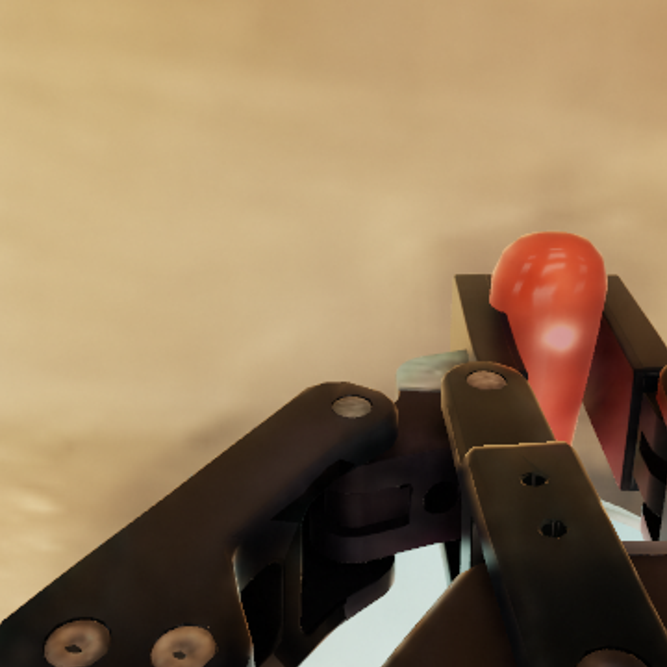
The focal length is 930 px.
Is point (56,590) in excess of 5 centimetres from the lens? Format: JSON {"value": true}
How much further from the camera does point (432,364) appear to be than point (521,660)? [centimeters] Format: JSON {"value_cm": 6}
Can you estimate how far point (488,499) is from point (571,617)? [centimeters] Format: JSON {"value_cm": 2}
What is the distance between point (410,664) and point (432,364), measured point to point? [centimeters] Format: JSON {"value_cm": 6}
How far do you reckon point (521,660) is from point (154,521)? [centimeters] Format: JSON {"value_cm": 4}
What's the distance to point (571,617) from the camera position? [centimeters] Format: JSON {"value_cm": 8}
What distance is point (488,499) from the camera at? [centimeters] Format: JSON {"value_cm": 10}
